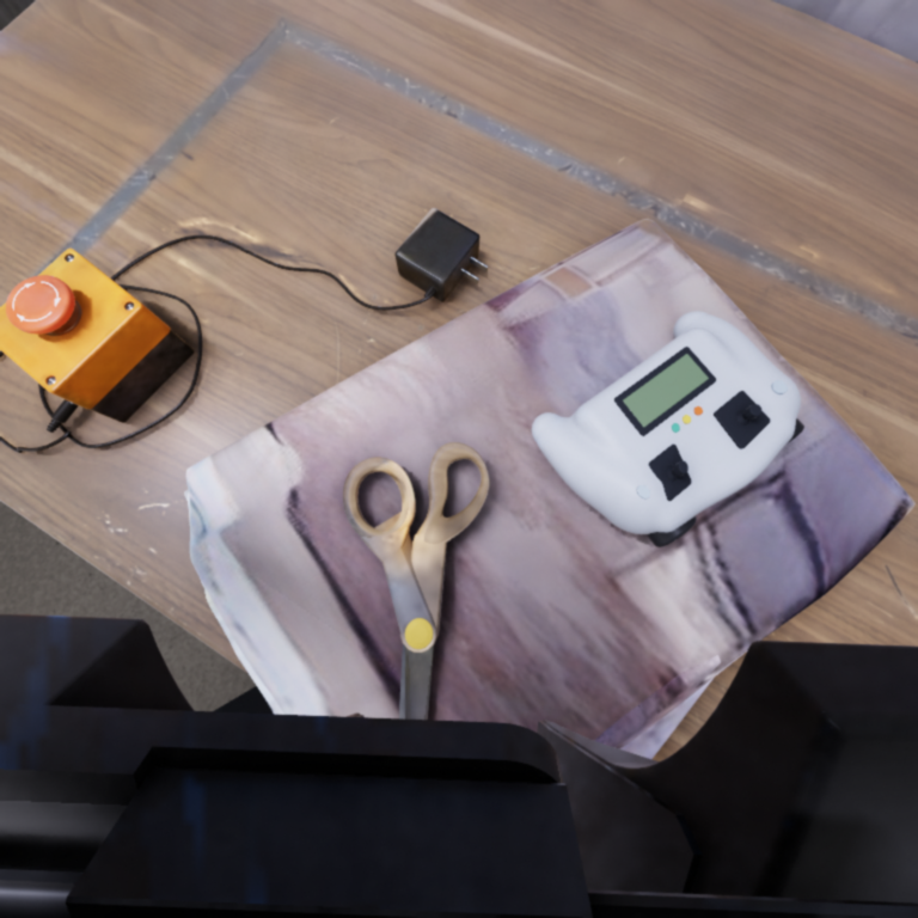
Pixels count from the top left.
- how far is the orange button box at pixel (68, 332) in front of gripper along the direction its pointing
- 0.188 m or so.
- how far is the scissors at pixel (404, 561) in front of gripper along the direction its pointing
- 0.130 m or so.
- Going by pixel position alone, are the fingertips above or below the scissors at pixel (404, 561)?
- In the photo, the fingertips are below the scissors at pixel (404, 561).
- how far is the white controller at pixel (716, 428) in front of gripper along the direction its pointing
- 0.155 m or so.
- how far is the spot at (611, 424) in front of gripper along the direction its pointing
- 0.153 m or so.
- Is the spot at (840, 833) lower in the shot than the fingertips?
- Yes.
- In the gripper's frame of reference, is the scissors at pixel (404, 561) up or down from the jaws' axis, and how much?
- Move the gripper 0.022 m down.
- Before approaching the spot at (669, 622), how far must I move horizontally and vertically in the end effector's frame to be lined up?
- Move the gripper 0.133 m right and 0.070 m down.
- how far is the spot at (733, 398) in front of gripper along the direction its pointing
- 0.164 m or so.
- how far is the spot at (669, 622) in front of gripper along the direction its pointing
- 0.139 m or so.
